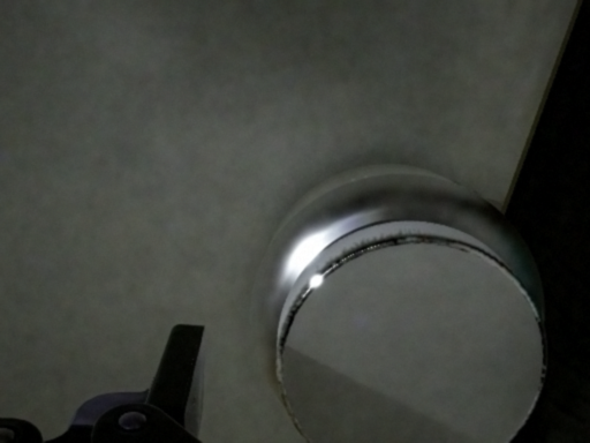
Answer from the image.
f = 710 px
Tell me the distance from the viewpoint to the round silver container at <379, 306>. Report lengths in centimetres. A rough figure will do. Don't use digits.
Answer: sixteen centimetres
Tell me the distance from the viewpoint to point <38, 164>. Report lengths in centimetres. A rough figure will do. Don't use digits.
Answer: twenty-two centimetres
Tell me the distance from the viewpoint to point <202, 264>. Report lengths in centimetres. A rough figure will do. Don't use digits.
Answer: twenty-three centimetres
Tell me the distance from the viewpoint to point <199, 329>. Report lengths in centimetres. A rough figure will do. Don't use digits.
Answer: fifteen centimetres
